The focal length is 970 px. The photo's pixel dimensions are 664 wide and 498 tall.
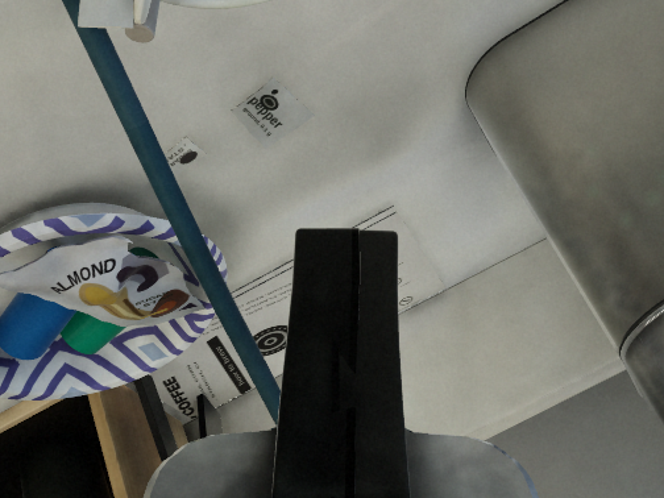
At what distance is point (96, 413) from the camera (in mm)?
570

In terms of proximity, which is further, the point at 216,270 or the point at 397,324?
the point at 216,270

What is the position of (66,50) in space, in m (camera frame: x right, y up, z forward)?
(-0.108, 0.081, 0.395)

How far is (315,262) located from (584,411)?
0.560 meters

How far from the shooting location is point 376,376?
9.3cm

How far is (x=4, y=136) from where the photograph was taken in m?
0.420

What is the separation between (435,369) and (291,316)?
0.561 metres

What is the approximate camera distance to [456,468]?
90 mm

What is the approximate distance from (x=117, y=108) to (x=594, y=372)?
0.412 m

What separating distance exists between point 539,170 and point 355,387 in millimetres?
378

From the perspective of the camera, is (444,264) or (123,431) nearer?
(123,431)

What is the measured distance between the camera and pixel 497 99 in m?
0.478

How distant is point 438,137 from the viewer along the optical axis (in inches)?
20.93

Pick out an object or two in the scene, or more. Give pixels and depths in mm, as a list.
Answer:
- blue cable (133, 121): 303 mm
- pouch (144, 301): 478 mm

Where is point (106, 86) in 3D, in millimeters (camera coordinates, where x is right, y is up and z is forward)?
(-69, 50, 296)

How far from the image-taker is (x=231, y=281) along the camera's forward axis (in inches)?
22.48

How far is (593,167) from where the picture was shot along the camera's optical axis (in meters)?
0.435

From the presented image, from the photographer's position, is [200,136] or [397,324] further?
[200,136]
